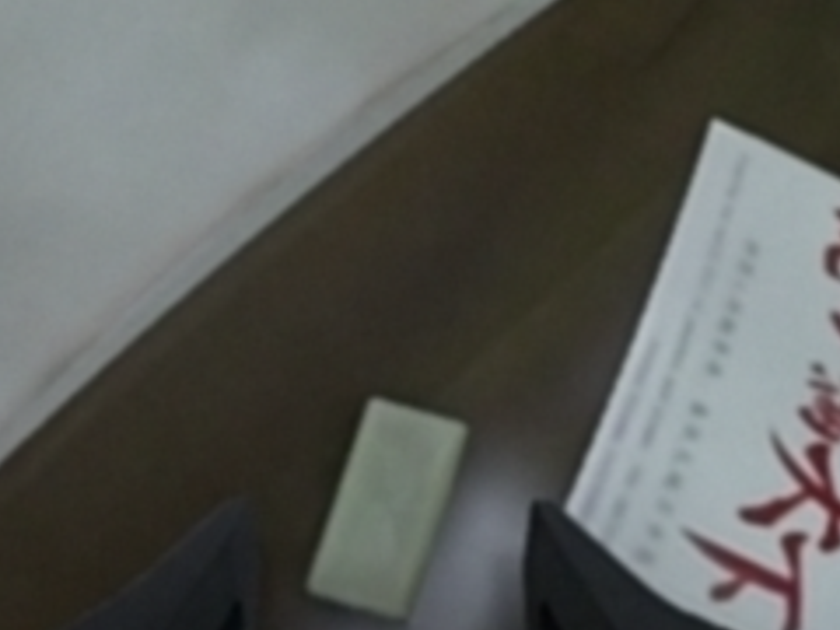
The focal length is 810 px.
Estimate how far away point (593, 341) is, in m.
0.15
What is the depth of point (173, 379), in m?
0.15
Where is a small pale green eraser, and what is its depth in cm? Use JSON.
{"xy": [379, 505], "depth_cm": 13.5}
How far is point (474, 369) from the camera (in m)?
0.15
